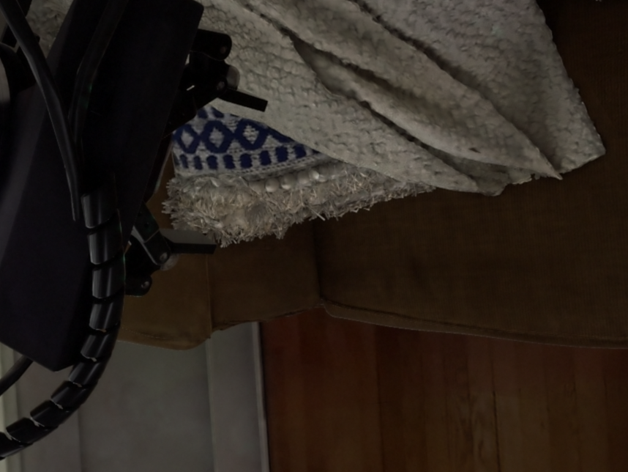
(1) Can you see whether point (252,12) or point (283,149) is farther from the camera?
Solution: point (283,149)
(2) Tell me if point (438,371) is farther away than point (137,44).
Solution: yes
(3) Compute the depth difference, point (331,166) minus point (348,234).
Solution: -0.177 meters
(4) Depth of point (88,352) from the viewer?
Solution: 0.246 meters
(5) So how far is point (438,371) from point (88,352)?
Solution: 1.300 meters
